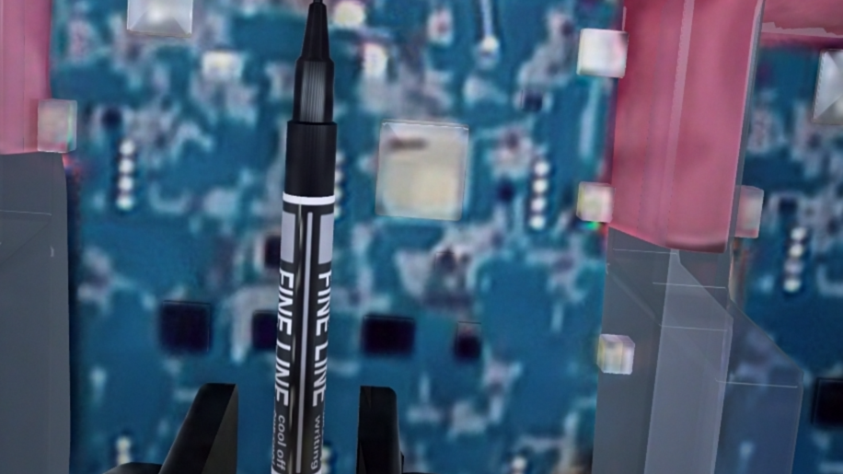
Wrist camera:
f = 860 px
[request] What's the sideways correction so the jaws line up with the spot at [820, 380]?
[reply] 106 millimeters to the right
[request] what correction lines the end effector up with the black marker pen seen at [301, 209]? horizontal and vertical
[reply] 1 millimeter to the right, 41 millimeters up
[request] From the fingertips, how far forward (along the gripper axis) is the black marker pen seen at [301, 209]?
[reply] Roughly 8 millimeters
[request] In gripper-forward terms, how far away is the spot at [820, 380] from the tips?
[reply] Roughly 19 millimeters
